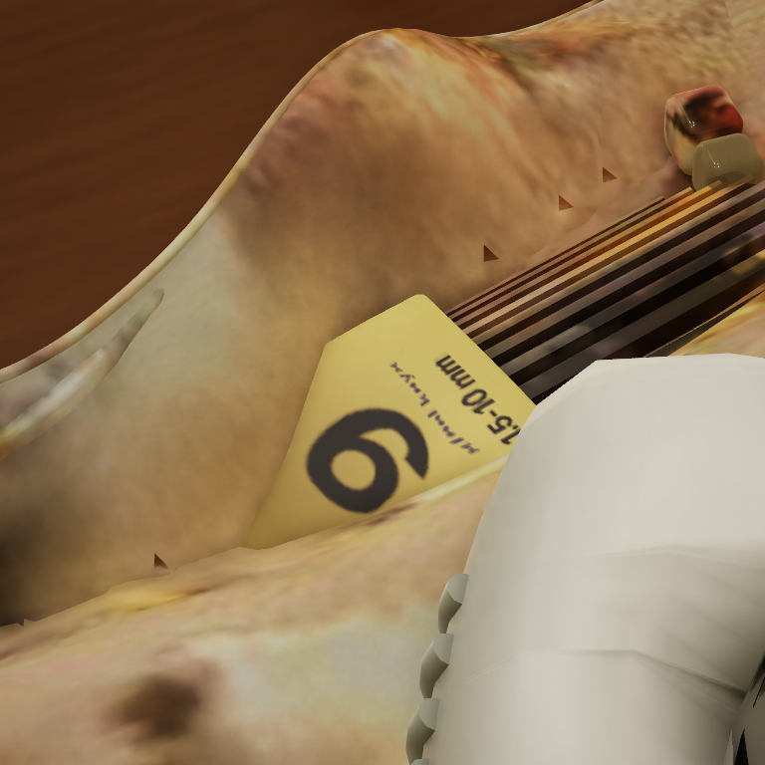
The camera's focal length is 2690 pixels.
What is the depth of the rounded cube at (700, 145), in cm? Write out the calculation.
Actual size ≈ 1.7 cm
Endpoints: (674, 159), (743, 125)
Size in pixels = √((743 - 674)² + (159 - 125)²) = 77 px
Distance from the camera = focal length · actual size / size in pixels = 2690 · 1.7 / 77 = 59.4 cm
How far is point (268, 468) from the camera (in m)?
0.511
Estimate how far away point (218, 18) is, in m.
0.624
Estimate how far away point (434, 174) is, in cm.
55.7
